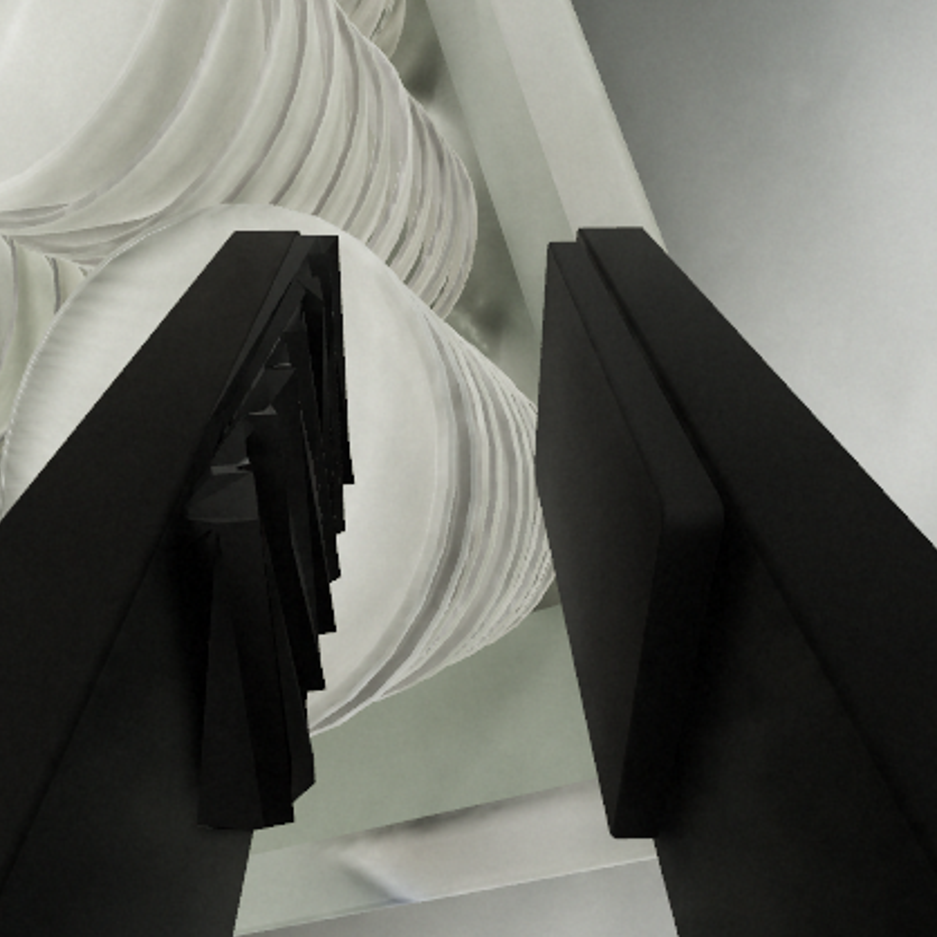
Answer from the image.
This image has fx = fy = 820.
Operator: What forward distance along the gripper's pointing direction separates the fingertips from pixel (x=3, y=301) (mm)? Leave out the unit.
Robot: 99
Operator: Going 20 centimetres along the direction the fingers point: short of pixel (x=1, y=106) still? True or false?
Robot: false
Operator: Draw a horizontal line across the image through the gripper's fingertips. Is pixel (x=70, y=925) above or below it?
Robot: below
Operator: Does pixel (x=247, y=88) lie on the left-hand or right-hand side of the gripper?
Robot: left
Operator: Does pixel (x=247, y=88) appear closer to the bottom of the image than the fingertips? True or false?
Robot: false
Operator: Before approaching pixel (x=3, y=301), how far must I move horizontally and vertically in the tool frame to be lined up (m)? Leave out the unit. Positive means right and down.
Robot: -0.097, 0.029
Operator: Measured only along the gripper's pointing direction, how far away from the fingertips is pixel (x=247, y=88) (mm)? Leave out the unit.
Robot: 69
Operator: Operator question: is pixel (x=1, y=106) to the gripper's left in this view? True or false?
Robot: true
